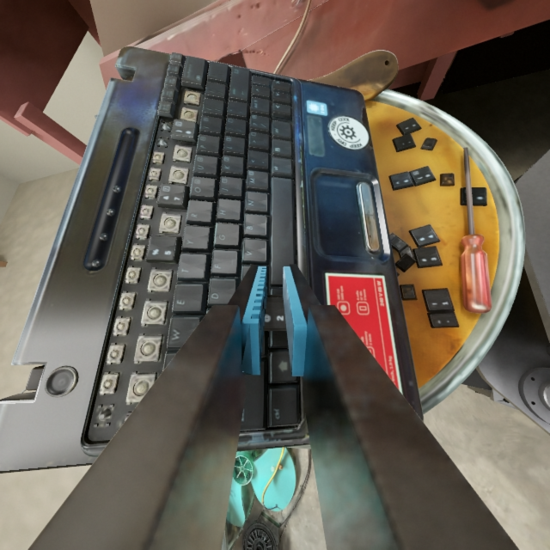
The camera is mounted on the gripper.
<question>ok so the spot at pixel (180, 71) and the spot at pixel (507, 15), which one is further away from the camera in this shot</question>
<answer>spot at pixel (507, 15)</answer>
<question>How far off is the red handled screwdriver at (471, 277) from whoever took this picture in centimeters?</question>
<answer>12.9</answer>
<question>How far into the scene is the spot at pixel (92, 106), counting from the camera in centimeters?</question>
<answer>106.9</answer>
<question>Can you tell how far the spot at pixel (128, 82) is from the camera in centimeters?</question>
<answer>13.6</answer>
<question>Order the spot at pixel (195, 161) and the spot at pixel (474, 153) by distance to the camera: which is closest?</question>
<answer>spot at pixel (195, 161)</answer>
<question>Is the spot at pixel (476, 185) at less than 37 cm from the camera?</question>
<answer>Yes.</answer>
